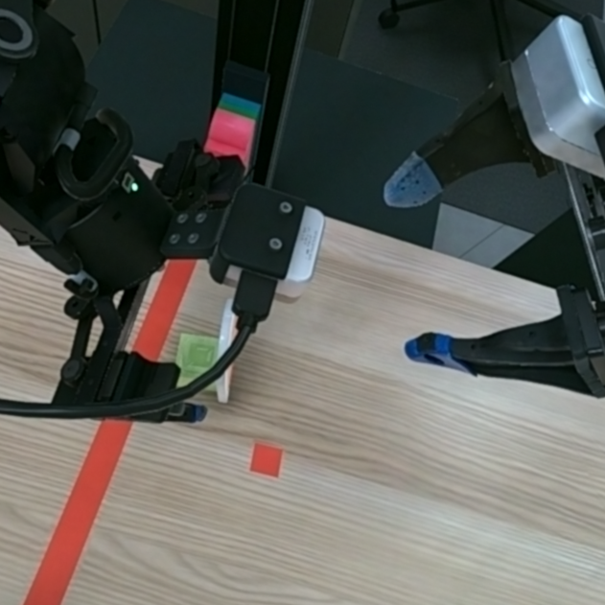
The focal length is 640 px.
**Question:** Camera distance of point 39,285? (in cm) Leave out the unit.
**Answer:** 45.9

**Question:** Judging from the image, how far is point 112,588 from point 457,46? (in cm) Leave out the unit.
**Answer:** 176.6

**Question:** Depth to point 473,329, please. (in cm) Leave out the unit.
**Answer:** 50.6

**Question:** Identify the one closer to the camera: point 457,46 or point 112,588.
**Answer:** point 112,588

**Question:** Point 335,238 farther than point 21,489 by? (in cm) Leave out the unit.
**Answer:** 12.6

